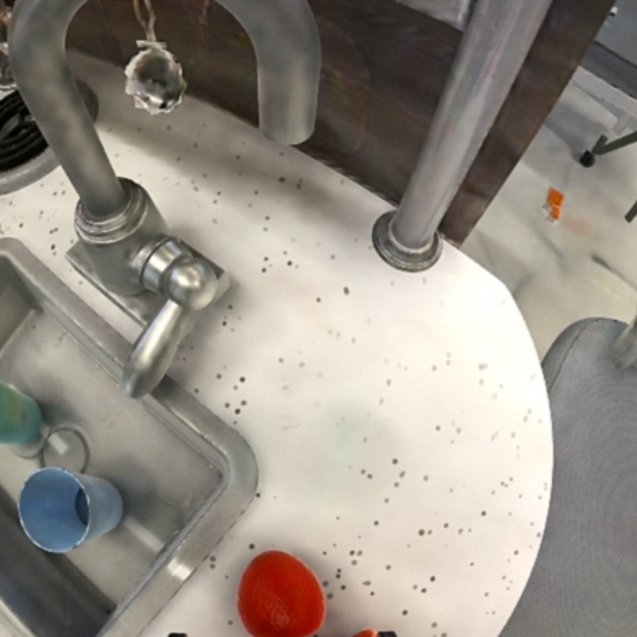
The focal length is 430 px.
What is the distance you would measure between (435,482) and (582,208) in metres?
1.16

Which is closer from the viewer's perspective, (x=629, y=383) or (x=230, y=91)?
(x=230, y=91)

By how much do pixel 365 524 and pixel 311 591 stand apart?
0.167ft

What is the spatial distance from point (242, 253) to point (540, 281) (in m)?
0.89

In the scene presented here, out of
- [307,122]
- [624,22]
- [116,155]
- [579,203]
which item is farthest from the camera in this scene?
[579,203]

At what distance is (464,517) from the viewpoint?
0.669 feet

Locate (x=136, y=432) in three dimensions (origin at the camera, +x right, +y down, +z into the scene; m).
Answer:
(-0.124, 0.078, 0.267)

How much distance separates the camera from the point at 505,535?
0.20 metres

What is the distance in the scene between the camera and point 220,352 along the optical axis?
0.23 meters

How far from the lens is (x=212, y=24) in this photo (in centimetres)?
22.6

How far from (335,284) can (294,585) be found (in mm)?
161

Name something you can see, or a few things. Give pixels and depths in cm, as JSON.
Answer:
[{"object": "tap spout", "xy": [50, 8], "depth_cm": 7.5}, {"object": "blue cup", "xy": [81, 501], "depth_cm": 24.4}, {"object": "tap lever", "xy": [188, 280], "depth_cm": 18.2}]

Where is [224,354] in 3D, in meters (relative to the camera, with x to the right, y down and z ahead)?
(-0.050, 0.019, 0.226)

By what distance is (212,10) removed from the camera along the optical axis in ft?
0.70

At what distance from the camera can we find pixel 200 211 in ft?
0.85

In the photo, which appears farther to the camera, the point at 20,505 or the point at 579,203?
the point at 579,203

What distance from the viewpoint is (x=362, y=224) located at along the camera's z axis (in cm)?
26.4

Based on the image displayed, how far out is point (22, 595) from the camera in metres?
0.17
